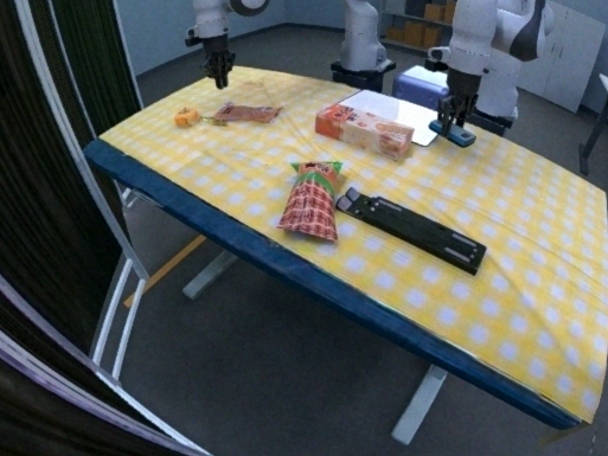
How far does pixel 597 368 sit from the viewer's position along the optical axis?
1.132ft

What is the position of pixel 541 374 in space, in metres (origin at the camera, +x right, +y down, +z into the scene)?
(0.337, 0.199, 0.358)

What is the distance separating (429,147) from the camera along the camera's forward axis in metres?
0.761

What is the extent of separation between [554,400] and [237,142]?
82.1 cm

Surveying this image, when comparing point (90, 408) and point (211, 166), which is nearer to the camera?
point (90, 408)

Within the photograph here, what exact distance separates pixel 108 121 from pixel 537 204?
6.436ft

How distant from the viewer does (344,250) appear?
1.761ft

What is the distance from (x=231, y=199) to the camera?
2.101 ft

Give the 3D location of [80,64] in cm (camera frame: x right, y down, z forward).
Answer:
(-111.2, -85.0, 129.1)

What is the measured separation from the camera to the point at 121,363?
1103 millimetres

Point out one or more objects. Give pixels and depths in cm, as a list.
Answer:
- brown packet (234, 109): 91.1 cm
- biscuit box (394, 142): 68.7 cm
- black folded stand (432, 232): 53.6 cm

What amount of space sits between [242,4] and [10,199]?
76.1 cm

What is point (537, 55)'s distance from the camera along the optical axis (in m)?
0.518

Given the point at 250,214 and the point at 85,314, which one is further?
the point at 85,314

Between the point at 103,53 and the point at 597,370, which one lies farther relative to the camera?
the point at 103,53

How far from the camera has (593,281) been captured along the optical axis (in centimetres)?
46.3

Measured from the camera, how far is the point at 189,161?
2.471 ft

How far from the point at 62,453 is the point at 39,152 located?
35.10 inches
